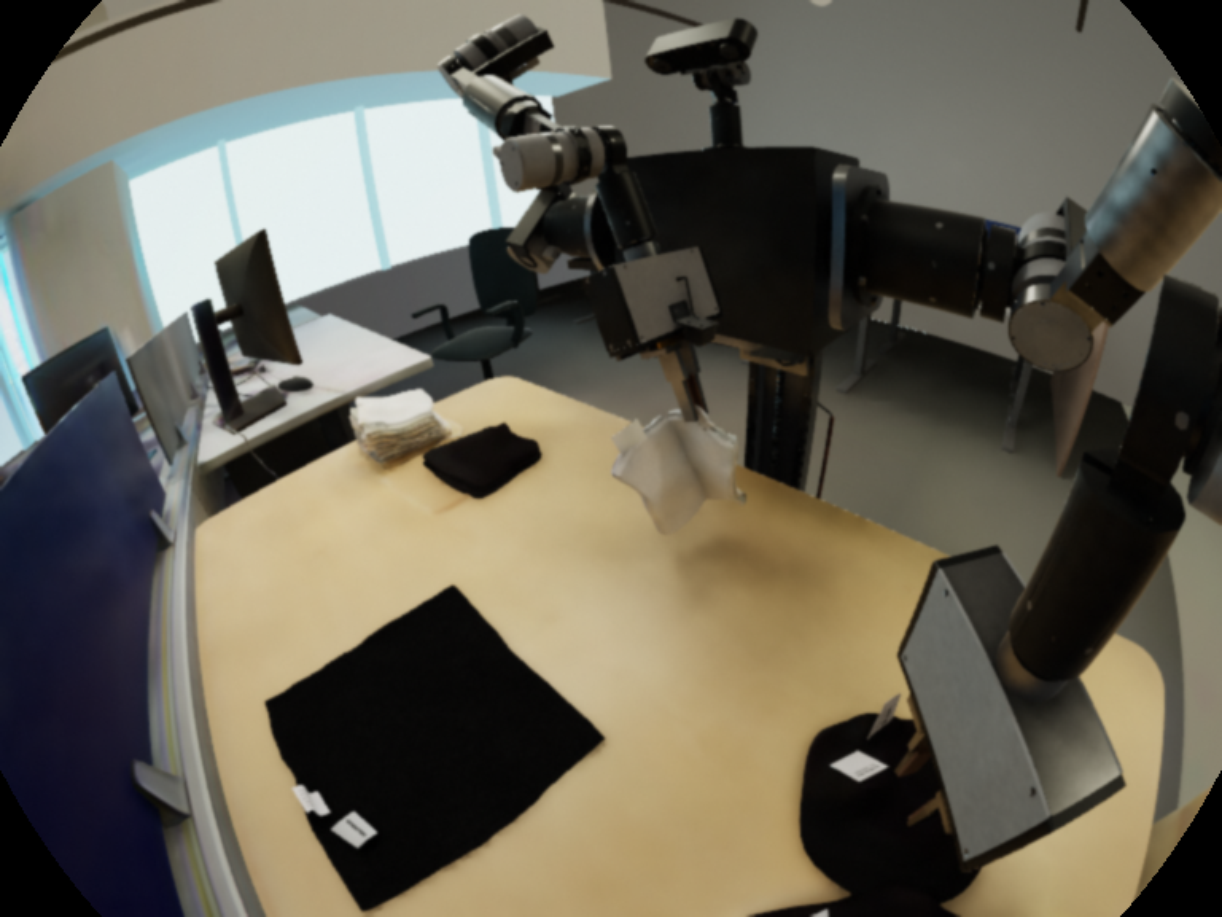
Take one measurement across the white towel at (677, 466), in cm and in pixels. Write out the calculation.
Real span ~ 12.9 cm
Edge pixels: (630, 486), (738, 443)
Span in pixels = sqrt((738 - 630)**2 + (486 - 443)**2) = 116 px
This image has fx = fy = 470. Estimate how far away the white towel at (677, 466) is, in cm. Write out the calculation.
Distance = focal length * real span / span in pixels = 470 * 12.9 / 116 = 52.3 cm
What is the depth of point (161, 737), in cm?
30.2
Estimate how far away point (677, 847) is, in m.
0.306
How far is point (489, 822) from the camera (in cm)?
33.2
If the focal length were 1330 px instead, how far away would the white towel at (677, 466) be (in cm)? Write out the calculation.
Distance = focal length * real span / span in pixels = 1330 * 12.9 / 116 = 147.9 cm
